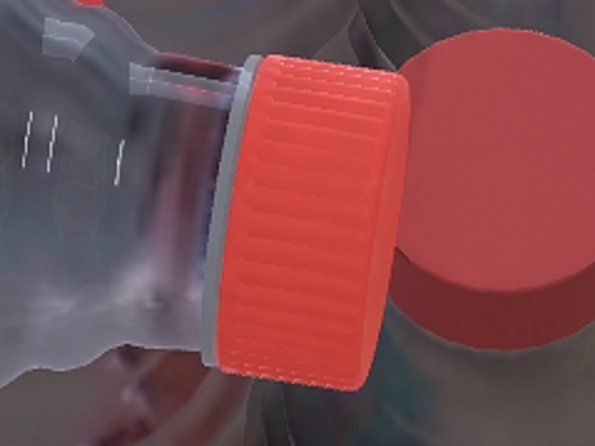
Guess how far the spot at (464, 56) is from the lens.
54.2 centimeters.
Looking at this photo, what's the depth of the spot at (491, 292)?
Approximately 52.8 centimeters.
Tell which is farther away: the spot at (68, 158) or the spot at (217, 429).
The spot at (217, 429) is further away.
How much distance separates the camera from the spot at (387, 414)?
It's 55.6 centimeters away.
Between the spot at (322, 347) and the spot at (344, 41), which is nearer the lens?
The spot at (322, 347).
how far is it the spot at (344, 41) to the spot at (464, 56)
Approximately 8.5 centimeters.
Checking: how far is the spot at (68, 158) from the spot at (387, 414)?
Around 7.3 centimeters, point to point.
